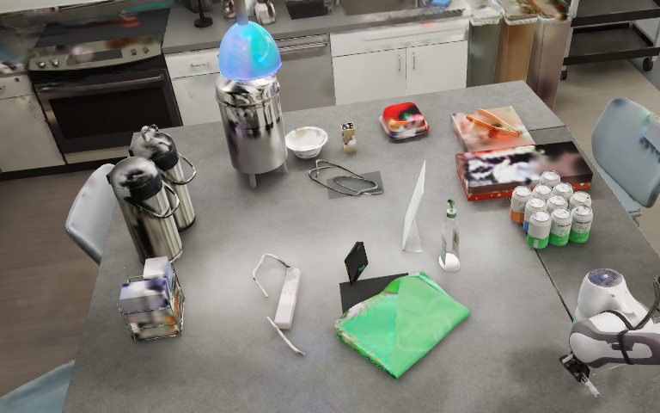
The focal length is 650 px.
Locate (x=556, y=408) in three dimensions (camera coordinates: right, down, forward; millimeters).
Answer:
(582, 518, 1670)

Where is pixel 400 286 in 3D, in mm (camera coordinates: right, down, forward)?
(216, 245, 2003)

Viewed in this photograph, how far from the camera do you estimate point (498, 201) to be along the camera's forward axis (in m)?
2.320

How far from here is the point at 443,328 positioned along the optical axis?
186.8cm

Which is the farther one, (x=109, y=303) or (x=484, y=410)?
(x=109, y=303)

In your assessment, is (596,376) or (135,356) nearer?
(596,376)

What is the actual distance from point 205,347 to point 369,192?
2.813ft

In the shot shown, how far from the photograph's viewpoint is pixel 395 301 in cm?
195.5

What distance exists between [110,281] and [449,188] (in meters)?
1.241

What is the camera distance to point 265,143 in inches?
93.92

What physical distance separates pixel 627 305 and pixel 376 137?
4.921 feet

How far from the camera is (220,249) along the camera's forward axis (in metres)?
2.249

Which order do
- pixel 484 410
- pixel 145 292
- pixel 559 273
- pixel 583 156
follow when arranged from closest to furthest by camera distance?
pixel 484 410, pixel 145 292, pixel 559 273, pixel 583 156

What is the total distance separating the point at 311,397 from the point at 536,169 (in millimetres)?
1178

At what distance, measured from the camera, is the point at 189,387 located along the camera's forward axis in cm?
181.7

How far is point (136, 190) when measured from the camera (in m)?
1.997

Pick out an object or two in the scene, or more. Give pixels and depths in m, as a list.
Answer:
- green cloth (415,307): 1.924 m
- white sign (410,243): 2.191 m
- white bowl (308,137): 2.687 m

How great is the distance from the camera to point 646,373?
172.5 centimetres
